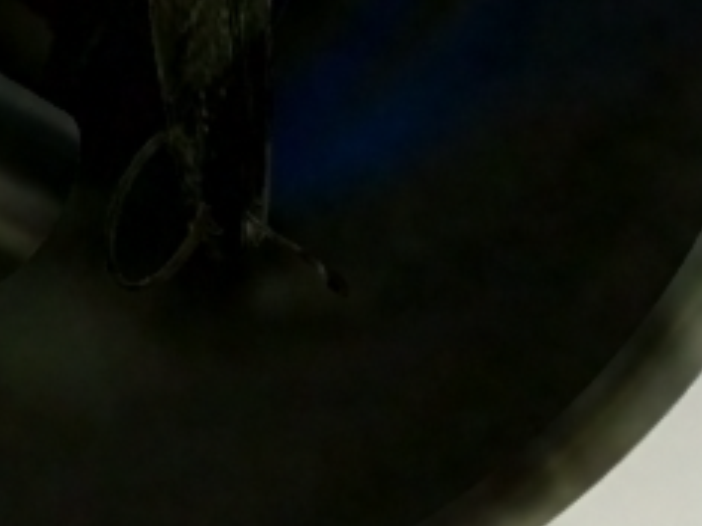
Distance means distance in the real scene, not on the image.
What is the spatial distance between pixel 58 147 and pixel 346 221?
47mm

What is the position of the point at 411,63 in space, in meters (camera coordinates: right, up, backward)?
(0.010, 0.033, -0.257)

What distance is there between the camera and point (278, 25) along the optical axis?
10.69 inches

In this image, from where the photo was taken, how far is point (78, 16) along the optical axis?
0.260 meters

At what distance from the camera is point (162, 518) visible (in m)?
0.226

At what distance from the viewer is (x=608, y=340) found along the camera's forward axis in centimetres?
20.6

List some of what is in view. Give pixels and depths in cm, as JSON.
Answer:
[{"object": "utensil", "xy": [224, 129], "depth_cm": 23.7}]

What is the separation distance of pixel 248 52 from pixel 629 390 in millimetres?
76

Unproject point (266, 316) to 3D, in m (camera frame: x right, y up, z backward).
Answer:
(-0.013, -0.008, -0.249)

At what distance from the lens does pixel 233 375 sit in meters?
0.243

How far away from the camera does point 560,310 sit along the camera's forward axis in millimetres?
214

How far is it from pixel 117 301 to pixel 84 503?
0.042 meters

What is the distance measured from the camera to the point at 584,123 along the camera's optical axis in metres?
0.218

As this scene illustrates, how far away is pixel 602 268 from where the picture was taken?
0.210m

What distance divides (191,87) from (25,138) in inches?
1.09
